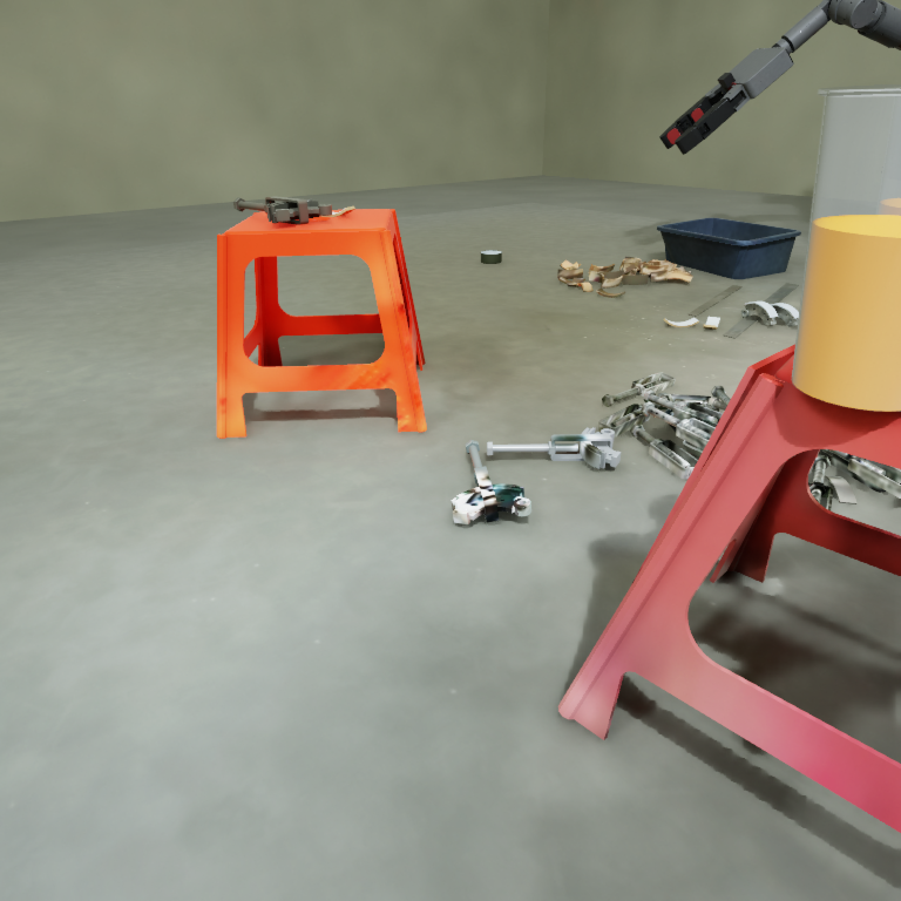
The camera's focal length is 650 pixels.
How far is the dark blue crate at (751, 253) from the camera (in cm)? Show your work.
Actual size ≈ 31.7 cm
Edges: (662, 239), (789, 257)
Size in the image = sqrt((789 - 662)^2 + (257 - 239)^2) = 128 px
Depth = focal length * actual size / size in the image = 650 * 31.7 / 128 = 161.0 cm
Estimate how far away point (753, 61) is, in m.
1.611
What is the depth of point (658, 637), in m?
0.398
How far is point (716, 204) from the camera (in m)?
2.909
